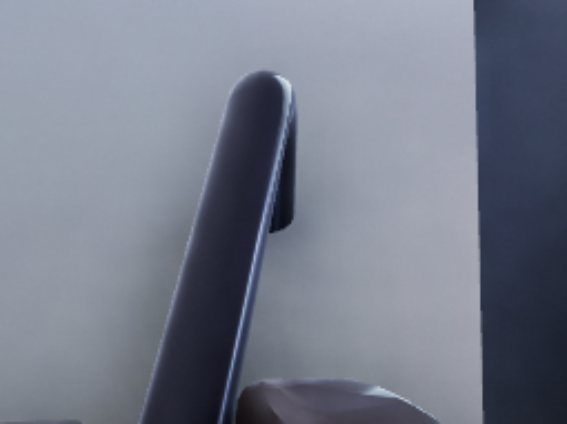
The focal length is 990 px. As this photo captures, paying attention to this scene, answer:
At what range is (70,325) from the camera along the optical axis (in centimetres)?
12.5

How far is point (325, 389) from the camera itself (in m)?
0.077

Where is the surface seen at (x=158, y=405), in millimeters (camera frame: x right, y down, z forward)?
(-11, 16, 83)

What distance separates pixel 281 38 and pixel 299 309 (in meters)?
0.062

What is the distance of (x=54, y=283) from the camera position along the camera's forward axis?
130 mm

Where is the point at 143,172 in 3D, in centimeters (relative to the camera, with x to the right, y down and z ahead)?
(-2.1, -0.6, 14.7)

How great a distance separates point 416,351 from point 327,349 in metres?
0.011

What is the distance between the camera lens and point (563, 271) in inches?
18.47

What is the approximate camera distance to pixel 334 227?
0.455 ft

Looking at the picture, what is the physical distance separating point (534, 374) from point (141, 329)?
0.428 metres

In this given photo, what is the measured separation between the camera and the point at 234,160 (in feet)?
0.346

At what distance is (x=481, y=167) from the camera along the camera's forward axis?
43.3 cm

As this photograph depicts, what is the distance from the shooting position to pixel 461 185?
145mm

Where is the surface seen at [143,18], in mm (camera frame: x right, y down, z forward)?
(-25, -35, 177)

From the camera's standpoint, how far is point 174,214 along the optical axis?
140 millimetres

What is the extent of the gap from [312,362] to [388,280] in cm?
1.7

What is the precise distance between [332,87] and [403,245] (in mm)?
37

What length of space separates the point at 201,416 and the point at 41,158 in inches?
3.06
